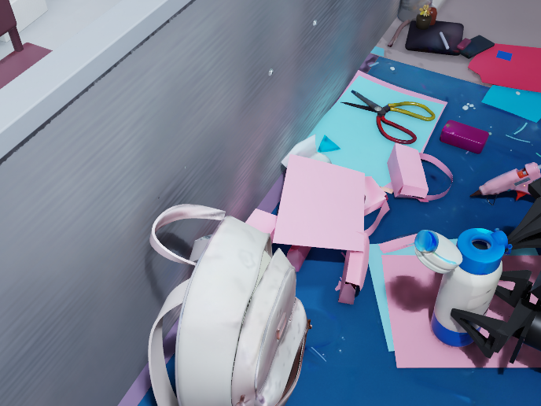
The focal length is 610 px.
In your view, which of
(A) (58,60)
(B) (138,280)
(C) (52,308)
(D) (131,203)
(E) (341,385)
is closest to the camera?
(A) (58,60)

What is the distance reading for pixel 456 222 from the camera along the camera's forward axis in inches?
42.98

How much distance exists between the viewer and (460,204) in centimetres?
112.3

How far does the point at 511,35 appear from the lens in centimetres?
153.2

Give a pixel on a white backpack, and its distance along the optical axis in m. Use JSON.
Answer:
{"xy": [218, 356], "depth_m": 0.657}

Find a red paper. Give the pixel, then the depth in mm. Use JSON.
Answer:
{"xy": [540, 71], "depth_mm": 1412}

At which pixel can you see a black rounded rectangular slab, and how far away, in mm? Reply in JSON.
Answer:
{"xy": [454, 37], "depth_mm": 1497}

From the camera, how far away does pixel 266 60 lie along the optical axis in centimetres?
92.6

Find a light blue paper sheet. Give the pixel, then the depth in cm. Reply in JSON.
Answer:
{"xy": [380, 293], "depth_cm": 98.0}

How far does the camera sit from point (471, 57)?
145.0cm

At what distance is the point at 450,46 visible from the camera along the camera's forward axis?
1.471 metres

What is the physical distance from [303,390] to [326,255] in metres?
0.254

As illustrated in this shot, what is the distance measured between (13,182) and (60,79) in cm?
9.6

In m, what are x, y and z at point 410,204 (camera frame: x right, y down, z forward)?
(0.259, 0.004, 1.121)

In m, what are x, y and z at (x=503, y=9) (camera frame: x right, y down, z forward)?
(0.615, -0.510, 1.621)

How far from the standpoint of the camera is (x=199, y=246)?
0.733 meters

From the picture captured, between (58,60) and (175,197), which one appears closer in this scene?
(58,60)

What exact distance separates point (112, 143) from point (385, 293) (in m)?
0.530

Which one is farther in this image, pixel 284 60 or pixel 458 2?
pixel 458 2

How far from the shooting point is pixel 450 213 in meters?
1.106

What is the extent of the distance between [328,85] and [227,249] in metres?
0.655

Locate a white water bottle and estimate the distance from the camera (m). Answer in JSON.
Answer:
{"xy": [470, 285], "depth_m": 0.795}

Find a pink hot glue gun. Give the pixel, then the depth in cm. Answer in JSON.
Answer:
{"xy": [506, 182], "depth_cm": 107.6}
